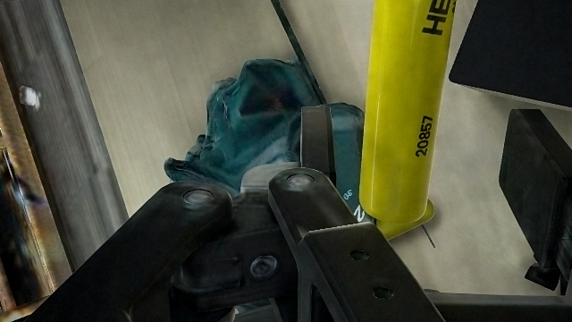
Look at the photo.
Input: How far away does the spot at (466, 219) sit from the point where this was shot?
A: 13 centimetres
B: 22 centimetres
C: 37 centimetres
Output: C: 37 centimetres
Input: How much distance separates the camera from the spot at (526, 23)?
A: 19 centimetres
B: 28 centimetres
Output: B: 28 centimetres
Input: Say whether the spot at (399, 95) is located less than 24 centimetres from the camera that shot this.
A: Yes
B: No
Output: A: Yes
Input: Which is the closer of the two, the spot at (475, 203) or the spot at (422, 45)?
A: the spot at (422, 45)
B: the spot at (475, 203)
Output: A: the spot at (422, 45)
